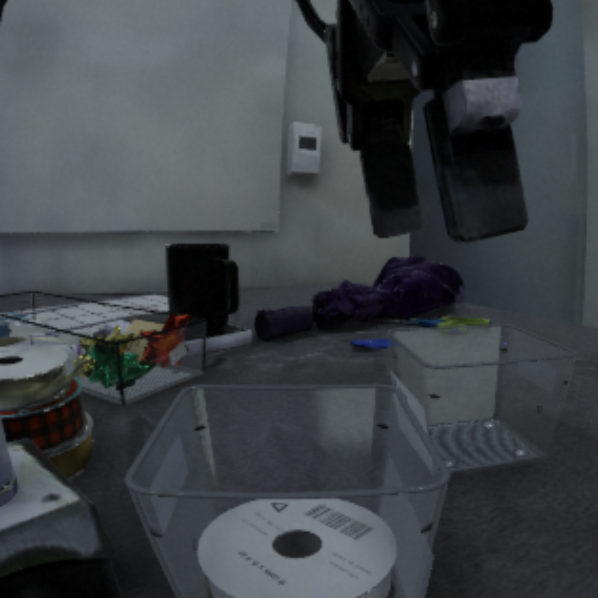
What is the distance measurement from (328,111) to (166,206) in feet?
1.551

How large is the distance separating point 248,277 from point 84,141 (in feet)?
1.595

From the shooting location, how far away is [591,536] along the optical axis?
204mm

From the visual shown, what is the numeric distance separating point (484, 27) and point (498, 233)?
53 millimetres

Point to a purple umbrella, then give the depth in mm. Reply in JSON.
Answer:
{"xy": [402, 292], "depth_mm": 782}

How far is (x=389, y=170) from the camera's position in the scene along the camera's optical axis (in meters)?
0.209

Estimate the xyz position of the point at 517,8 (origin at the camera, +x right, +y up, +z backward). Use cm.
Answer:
(4.4, 6.2, -8.8)

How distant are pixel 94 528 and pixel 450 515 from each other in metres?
0.177

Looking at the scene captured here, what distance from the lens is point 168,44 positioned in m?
1.023

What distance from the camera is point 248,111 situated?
113.0 cm

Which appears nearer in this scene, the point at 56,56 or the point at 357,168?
the point at 56,56

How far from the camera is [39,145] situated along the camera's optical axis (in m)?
0.945

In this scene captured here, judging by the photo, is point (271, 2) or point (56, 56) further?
point (271, 2)

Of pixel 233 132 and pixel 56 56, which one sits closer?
pixel 56 56

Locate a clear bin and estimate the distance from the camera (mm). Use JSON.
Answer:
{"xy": [473, 378], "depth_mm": 264}

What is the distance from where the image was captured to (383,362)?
0.542 meters

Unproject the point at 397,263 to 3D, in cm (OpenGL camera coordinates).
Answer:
(17.1, 6.1, -87.0)

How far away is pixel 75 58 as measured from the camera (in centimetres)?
94.2

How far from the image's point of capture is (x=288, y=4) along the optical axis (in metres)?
1.121
